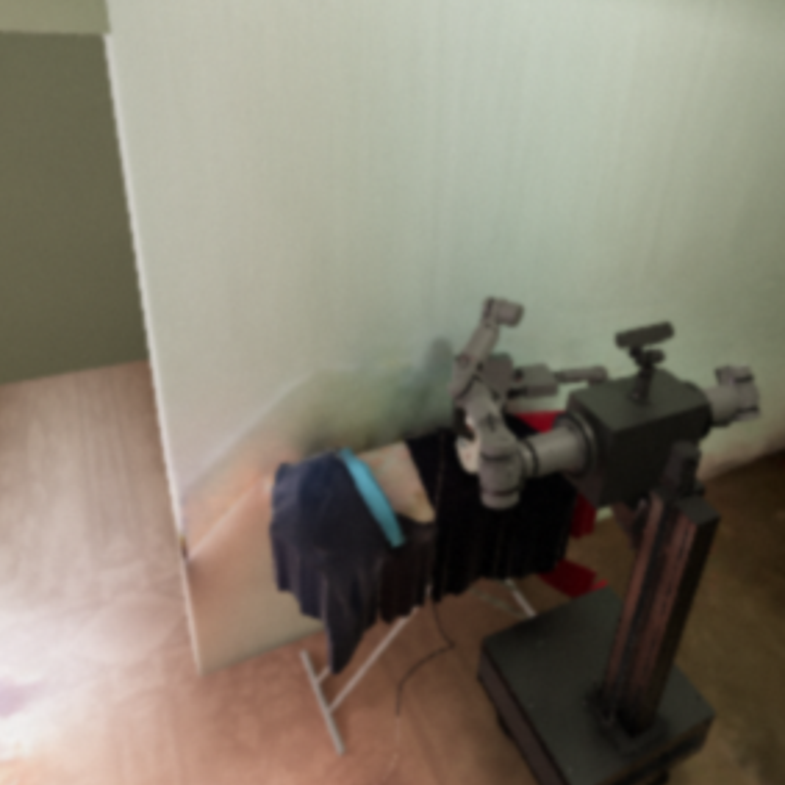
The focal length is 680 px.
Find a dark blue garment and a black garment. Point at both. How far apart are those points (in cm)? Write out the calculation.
Dark blue garment: at (325, 586), depth: about 181.0 cm
Black garment: at (406, 558), depth: about 191.6 cm
Offset in the image plane: about 20.4 cm
Depth offset = 191.6 - 181.0 = 10.6 cm
Total distance = sqrt(offset in the image plane^2 + depth offset^2) = sqrt(20.4^2 + 10.6^2) = 23.0 cm
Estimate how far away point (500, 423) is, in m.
1.64
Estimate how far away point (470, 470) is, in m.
2.08
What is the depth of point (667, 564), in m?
1.67
